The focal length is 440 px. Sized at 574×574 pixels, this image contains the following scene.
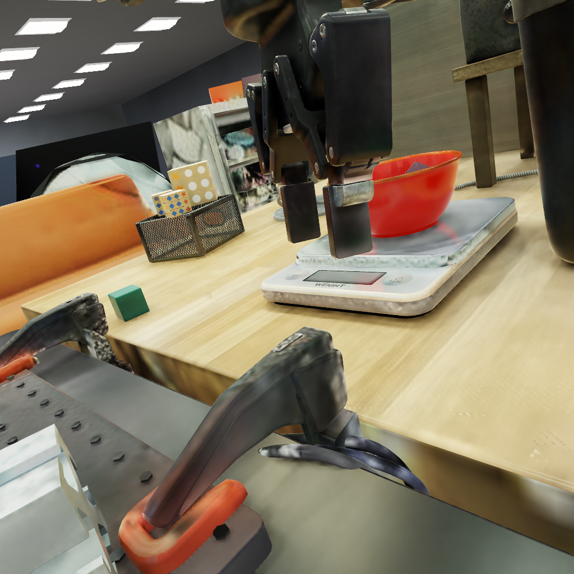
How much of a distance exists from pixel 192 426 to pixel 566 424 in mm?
169

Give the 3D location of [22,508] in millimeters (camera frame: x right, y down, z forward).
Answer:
(-66, 56, 111)

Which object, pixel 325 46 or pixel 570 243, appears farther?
pixel 570 243

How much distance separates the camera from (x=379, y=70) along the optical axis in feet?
0.60

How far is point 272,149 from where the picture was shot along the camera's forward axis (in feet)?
0.88

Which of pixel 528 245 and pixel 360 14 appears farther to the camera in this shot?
pixel 528 245

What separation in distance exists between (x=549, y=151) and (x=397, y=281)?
0.12m

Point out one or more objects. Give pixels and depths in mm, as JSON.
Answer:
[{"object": "patterned cube", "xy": [177, 199], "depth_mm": 569}, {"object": "dark wooden furniture", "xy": [484, 155], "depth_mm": 542}, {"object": "black wire basket", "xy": [160, 242], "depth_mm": 611}, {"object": "kitchen scale", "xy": [459, 245], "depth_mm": 308}, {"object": "green block", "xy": [131, 300], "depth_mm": 417}]

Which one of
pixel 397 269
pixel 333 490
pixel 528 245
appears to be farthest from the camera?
pixel 528 245

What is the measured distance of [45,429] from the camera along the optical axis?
0.487ft

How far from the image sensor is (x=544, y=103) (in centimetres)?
25.8

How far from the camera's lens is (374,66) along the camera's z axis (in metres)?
0.18

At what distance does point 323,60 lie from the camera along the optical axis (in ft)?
0.60

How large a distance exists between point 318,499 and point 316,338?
63 mm

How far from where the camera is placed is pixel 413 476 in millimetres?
183

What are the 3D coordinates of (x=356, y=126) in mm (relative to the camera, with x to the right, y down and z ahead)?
(30, -68, 187)

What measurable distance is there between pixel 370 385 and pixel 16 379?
0.834 ft

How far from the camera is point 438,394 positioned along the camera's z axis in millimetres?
206
